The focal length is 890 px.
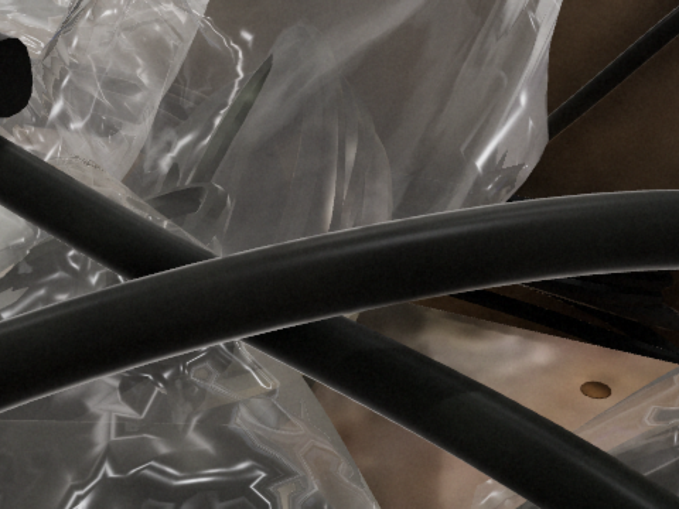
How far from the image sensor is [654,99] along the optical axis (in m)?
0.162

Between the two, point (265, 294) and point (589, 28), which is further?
point (589, 28)

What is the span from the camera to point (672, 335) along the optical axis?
0.580ft

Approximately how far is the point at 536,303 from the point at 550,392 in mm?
42

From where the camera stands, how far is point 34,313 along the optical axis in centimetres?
6.6

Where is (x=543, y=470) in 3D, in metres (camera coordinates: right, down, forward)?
(0.016, 0.016, 0.069)

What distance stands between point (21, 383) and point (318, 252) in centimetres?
2.4

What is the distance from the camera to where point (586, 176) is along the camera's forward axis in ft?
0.574

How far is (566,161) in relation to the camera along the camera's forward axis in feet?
0.578

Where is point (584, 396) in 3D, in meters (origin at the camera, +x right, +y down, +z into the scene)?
(0.041, 0.024, 0.152)

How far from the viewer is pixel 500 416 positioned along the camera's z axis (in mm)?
72

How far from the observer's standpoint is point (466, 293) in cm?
18.3

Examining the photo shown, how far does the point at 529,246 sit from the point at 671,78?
103mm

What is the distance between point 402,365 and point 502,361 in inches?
3.53

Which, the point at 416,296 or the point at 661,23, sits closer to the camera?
the point at 416,296

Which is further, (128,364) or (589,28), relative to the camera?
(589,28)

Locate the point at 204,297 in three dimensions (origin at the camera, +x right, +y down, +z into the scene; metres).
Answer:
(-0.010, 0.003, 0.066)

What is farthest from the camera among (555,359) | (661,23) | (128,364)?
(555,359)

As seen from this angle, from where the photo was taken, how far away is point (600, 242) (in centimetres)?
7.0

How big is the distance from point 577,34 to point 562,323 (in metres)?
0.054

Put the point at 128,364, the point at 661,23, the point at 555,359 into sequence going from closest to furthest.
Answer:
the point at 128,364 < the point at 661,23 < the point at 555,359

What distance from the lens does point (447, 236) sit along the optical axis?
0.226ft

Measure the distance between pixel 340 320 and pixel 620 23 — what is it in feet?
0.342
